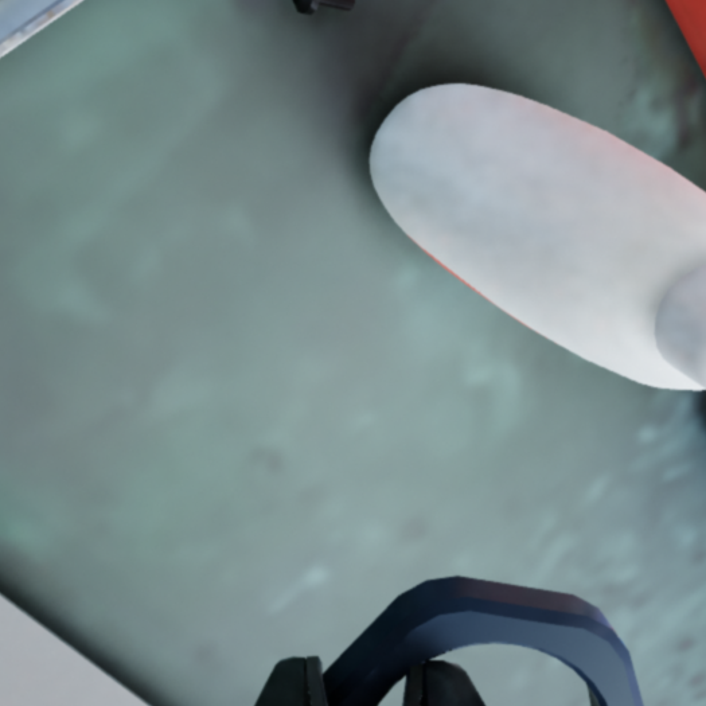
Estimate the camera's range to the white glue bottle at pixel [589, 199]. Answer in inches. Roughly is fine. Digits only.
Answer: 5
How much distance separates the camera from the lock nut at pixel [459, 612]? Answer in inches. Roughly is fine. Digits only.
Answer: 3
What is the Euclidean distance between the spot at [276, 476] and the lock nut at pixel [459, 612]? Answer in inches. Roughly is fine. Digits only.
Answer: 5
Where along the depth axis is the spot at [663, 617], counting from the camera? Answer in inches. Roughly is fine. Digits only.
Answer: 9
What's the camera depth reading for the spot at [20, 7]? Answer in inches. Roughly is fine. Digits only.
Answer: 5
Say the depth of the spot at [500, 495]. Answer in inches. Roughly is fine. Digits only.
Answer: 8
